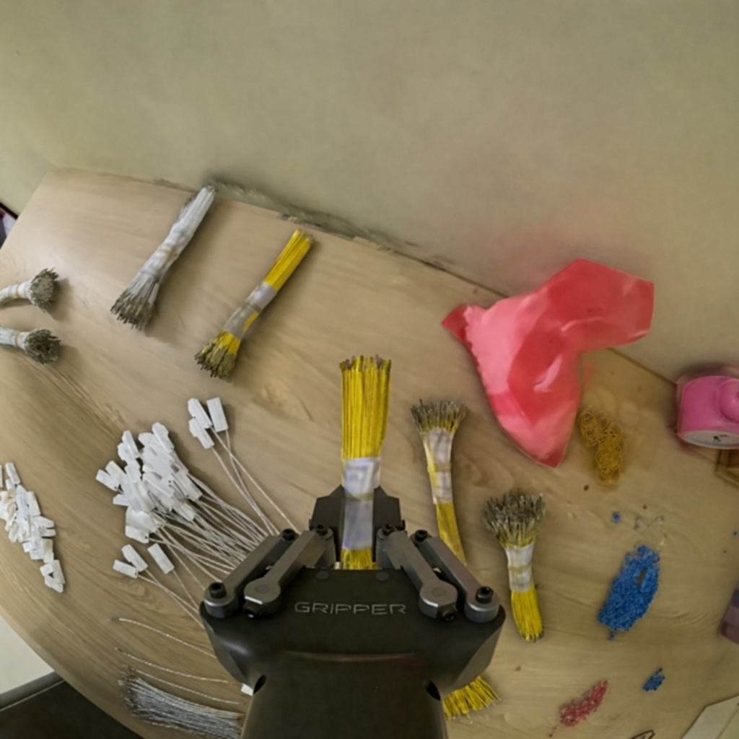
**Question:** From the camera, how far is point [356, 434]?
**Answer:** 19.4cm

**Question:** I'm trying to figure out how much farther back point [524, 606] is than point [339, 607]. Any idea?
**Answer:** 13.6cm

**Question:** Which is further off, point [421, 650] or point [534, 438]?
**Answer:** point [534, 438]

